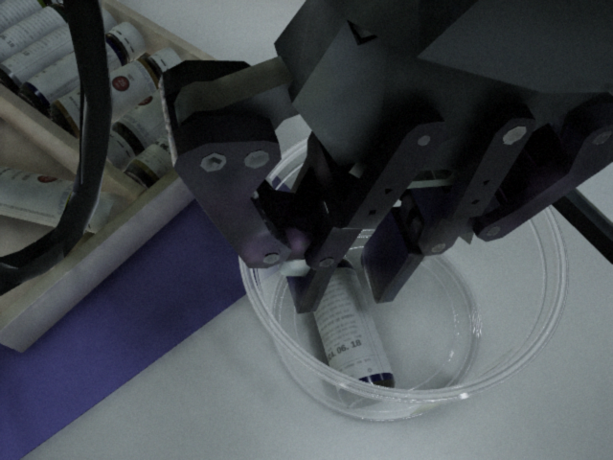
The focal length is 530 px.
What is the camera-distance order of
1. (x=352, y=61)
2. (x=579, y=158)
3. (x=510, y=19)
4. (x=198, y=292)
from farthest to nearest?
(x=198, y=292) > (x=579, y=158) > (x=352, y=61) > (x=510, y=19)

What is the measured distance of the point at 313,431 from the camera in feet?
0.73

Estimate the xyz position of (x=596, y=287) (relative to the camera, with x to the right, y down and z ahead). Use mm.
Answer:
(142, 28, 260)

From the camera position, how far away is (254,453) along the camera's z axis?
8.61 inches

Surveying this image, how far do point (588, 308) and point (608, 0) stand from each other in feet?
0.69

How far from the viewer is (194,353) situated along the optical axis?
241mm

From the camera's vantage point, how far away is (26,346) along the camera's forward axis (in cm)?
23.6

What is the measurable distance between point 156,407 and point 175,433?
14 mm

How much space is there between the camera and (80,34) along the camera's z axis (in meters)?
0.07

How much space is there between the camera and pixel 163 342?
243 millimetres

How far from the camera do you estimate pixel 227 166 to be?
11.5 cm

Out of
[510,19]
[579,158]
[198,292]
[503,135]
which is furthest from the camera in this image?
[198,292]

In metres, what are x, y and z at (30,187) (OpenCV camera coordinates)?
(-0.133, -0.021, 0.256)

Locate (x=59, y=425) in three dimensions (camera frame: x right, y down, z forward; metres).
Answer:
(-0.104, 0.082, 0.223)

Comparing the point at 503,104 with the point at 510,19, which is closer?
the point at 510,19

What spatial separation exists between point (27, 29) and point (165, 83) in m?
0.26

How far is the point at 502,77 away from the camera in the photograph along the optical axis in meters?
0.09

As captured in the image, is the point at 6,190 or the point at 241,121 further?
the point at 6,190

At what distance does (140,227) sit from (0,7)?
0.19 metres

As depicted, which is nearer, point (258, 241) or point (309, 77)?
point (309, 77)

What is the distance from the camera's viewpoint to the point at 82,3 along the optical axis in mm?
68

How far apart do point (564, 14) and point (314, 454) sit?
18.9cm
